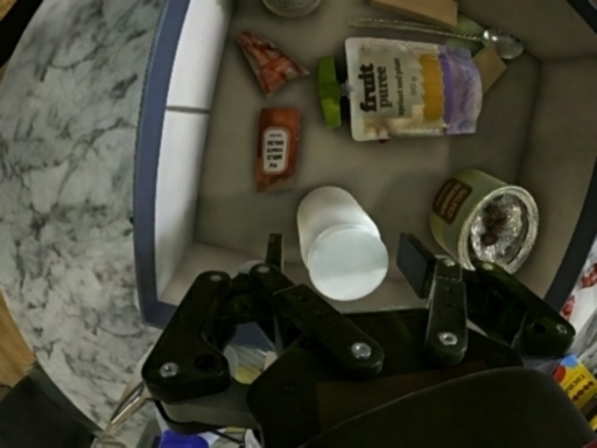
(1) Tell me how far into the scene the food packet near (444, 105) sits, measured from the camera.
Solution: 19.2 cm
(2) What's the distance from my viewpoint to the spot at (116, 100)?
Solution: 21.6 cm
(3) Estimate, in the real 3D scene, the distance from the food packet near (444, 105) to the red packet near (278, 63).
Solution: 12.7 cm
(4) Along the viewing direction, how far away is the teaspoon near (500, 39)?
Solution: 20.2 cm
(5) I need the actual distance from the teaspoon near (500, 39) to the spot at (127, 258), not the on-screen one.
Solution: 42.1 cm
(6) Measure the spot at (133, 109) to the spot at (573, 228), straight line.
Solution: 38.5 cm
